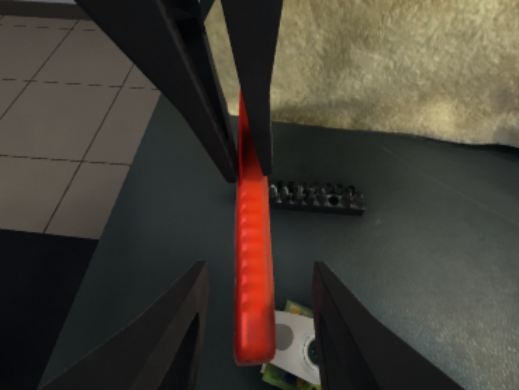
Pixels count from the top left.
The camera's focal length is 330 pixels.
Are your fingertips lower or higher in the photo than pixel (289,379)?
Higher.

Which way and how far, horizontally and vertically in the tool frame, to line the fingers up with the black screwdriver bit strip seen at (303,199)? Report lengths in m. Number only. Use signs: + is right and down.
0.026, 0.042

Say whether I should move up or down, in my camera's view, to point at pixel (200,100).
up

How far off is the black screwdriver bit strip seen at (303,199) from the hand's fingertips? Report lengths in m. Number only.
0.122

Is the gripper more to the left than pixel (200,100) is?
No.

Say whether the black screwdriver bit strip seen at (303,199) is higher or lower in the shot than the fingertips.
Higher.

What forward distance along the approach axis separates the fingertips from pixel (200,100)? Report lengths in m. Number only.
0.016

